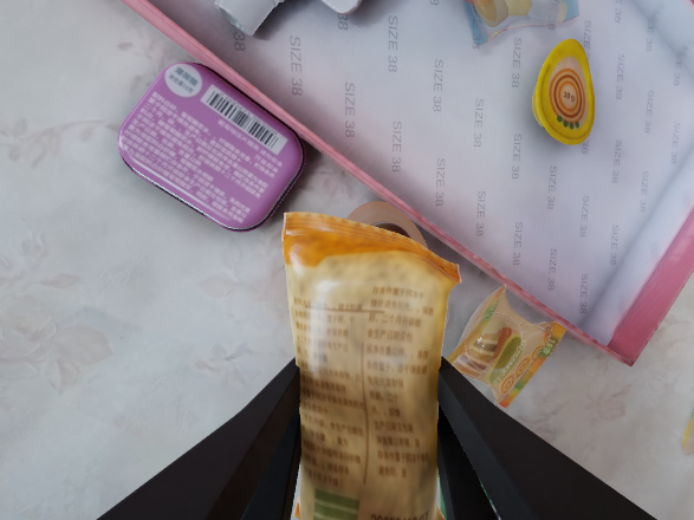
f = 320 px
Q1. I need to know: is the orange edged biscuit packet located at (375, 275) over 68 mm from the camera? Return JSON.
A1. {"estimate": true}

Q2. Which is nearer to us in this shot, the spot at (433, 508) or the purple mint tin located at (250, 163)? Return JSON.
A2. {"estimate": "spot at (433, 508)"}

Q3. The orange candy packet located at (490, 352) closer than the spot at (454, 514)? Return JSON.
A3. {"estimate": false}

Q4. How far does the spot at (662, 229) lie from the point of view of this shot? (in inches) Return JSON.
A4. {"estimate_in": 6.3}

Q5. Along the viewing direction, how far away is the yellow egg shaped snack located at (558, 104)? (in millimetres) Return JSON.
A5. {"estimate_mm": 139}

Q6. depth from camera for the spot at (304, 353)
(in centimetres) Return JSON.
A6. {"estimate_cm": 9.3}

